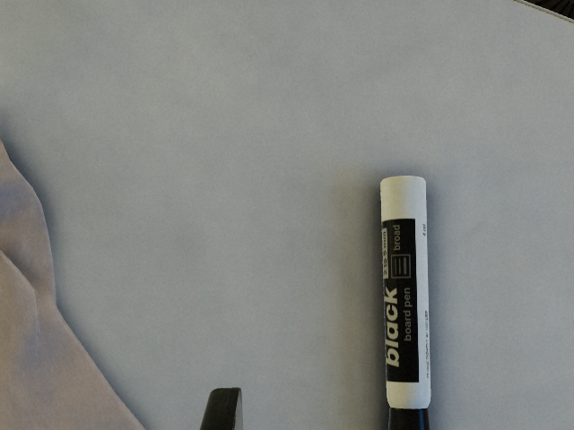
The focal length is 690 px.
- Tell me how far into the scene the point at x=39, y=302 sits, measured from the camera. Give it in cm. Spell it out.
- twenty-eight centimetres
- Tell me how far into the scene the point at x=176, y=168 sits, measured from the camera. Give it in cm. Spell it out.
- twenty-nine centimetres
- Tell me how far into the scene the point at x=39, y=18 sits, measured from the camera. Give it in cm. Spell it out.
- thirty-one centimetres
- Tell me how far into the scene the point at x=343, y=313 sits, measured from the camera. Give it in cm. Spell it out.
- twenty-nine centimetres
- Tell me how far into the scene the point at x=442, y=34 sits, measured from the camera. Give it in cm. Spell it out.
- thirty-one centimetres
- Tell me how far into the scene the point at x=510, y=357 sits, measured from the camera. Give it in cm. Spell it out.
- twenty-eight centimetres
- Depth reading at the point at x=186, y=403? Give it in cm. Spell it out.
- twenty-eight centimetres
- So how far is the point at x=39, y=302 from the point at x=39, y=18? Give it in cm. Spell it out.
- thirteen centimetres
